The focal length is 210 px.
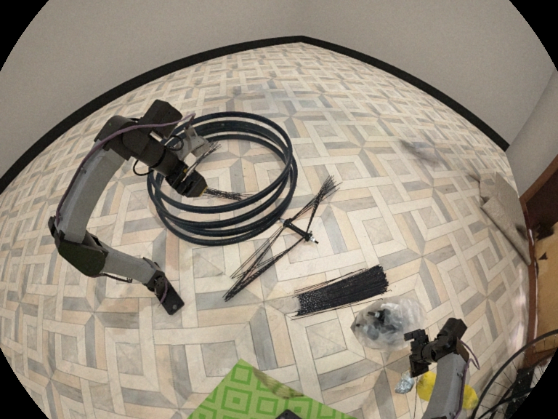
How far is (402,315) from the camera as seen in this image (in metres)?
0.59

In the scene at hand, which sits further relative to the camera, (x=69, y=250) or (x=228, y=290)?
(x=228, y=290)

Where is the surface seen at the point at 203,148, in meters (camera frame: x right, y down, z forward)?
(-0.173, -0.141, 0.458)

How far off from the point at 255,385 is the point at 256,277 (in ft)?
1.16

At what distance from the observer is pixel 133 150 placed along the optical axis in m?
0.31

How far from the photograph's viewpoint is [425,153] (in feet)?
3.78

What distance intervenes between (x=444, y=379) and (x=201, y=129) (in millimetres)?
1296

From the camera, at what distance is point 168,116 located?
357 millimetres

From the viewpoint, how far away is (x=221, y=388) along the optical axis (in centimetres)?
46.8

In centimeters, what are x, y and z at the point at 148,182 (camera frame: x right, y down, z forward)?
(-54.3, -11.4, 77.5)

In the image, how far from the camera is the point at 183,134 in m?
0.97

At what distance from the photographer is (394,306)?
615 mm

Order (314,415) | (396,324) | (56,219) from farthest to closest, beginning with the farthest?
1. (396,324)
2. (314,415)
3. (56,219)

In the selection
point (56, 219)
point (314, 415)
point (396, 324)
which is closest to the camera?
point (56, 219)

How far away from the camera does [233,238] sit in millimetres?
731

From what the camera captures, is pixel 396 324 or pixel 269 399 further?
pixel 396 324

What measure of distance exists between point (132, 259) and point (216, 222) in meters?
0.30

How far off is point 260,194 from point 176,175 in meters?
0.35

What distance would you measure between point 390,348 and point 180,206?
2.896ft

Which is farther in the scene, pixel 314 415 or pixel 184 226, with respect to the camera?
pixel 184 226

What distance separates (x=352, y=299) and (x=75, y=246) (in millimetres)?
755

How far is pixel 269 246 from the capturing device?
0.73m

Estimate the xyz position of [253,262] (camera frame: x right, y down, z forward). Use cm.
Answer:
(-8.5, 17.8, 70.8)
